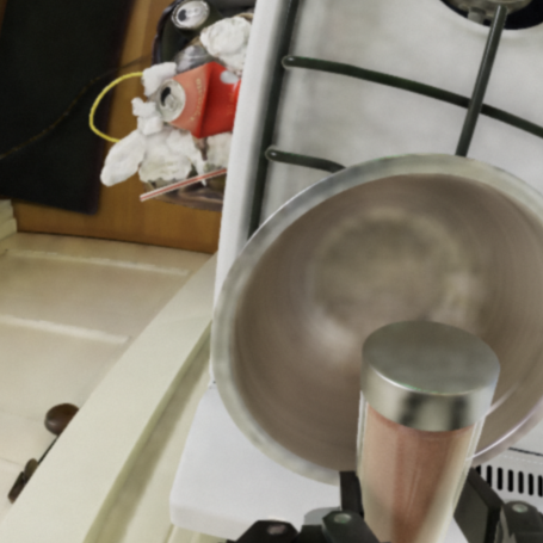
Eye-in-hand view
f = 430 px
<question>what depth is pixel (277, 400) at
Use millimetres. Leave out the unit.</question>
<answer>226</answer>
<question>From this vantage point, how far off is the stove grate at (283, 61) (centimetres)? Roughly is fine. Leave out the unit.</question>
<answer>23</answer>
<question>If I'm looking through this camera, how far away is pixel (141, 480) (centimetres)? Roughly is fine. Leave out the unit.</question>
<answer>39</answer>
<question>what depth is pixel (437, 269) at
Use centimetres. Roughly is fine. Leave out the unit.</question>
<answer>26</answer>
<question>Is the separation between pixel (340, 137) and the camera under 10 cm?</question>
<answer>no</answer>
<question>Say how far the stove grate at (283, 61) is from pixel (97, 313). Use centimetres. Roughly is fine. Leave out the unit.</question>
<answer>81</answer>
